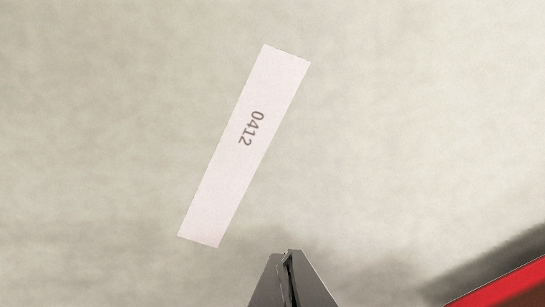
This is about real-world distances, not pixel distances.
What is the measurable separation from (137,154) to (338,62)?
5.6 centimetres

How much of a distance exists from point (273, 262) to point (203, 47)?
5.1cm

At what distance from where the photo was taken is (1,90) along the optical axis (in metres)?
0.14

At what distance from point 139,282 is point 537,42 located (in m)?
0.12

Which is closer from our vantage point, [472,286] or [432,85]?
[432,85]

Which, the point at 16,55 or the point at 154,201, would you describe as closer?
the point at 16,55

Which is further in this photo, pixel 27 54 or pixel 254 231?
pixel 254 231

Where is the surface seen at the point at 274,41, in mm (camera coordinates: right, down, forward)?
(0, -25, 140)

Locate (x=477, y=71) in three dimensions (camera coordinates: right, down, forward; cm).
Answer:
(4.9, -2.0, 14.5)

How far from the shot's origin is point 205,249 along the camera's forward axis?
0.17 meters

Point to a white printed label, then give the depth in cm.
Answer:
(234, 171), 15.8 cm

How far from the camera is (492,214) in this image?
0.17 m

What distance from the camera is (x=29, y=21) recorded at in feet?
0.44

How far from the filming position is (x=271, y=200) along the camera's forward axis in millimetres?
165

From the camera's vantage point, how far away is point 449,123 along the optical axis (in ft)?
0.50

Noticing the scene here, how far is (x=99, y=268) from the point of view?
17.7cm

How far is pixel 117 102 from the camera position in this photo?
147mm
